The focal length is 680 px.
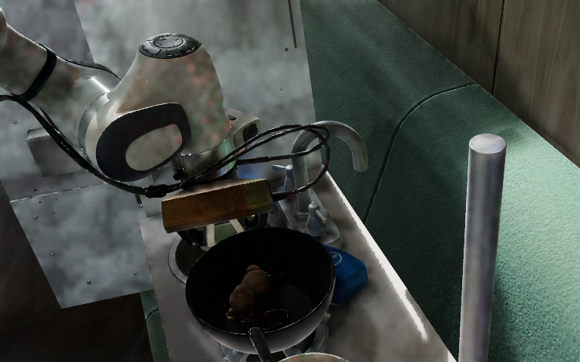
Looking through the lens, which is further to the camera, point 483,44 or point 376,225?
point 376,225

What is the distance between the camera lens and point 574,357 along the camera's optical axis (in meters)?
0.93

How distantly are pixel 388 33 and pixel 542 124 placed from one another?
51.4 centimetres

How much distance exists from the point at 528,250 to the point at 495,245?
1.852 ft

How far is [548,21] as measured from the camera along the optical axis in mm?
1129

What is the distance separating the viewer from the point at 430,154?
1.27 meters

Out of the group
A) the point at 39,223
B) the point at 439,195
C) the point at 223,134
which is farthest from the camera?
the point at 39,223

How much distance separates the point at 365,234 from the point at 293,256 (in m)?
0.14

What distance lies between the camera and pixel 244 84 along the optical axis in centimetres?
96.8

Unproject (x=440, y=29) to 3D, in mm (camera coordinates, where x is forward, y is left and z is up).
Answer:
(1497, -332, 336)

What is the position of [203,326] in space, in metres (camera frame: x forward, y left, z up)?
(0.729, 0.093, -0.157)

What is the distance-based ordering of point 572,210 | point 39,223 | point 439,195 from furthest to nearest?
point 39,223 > point 439,195 > point 572,210

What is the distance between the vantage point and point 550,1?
1112 millimetres

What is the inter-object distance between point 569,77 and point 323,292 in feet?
1.98

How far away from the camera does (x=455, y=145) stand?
48.80 inches

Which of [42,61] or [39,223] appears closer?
[42,61]

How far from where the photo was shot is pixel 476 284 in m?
0.53

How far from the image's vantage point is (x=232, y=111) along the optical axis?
91.1 centimetres

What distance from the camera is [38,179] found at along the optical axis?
4.166ft

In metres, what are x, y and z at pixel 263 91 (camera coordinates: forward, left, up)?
(0.984, 0.038, 0.130)

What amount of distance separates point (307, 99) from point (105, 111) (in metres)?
0.36

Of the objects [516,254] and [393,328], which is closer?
[393,328]

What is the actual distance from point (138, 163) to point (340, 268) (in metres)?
0.28
